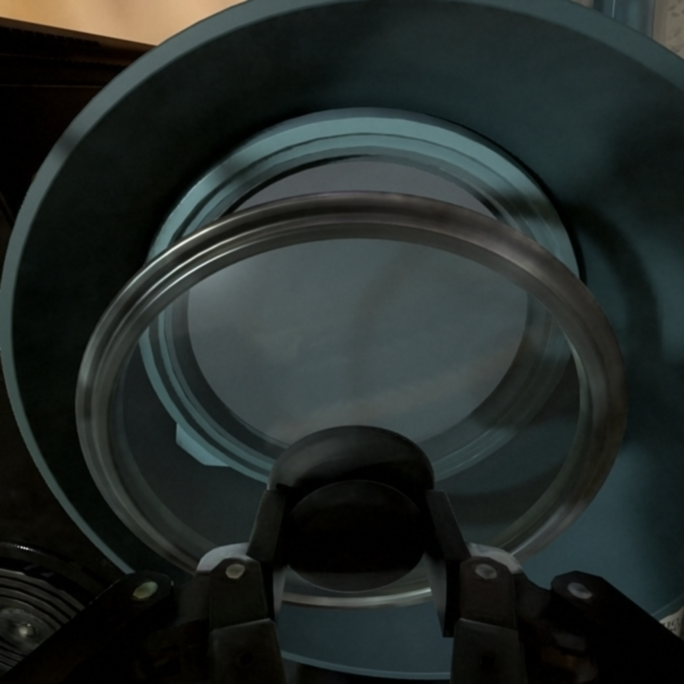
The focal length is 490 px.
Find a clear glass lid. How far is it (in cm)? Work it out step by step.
Position in the image: (497, 370)
Opposite edges: (75, 400), (627, 400)
Size in pixels = 627 - 75 = 552 px
Physical size ≈ 18.0 cm
Depth = focal length * physical size / size in pixels = 490 * 18.0 / 552 = 16.0 cm
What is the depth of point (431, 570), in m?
0.14
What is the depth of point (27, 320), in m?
0.19
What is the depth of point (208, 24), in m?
0.13
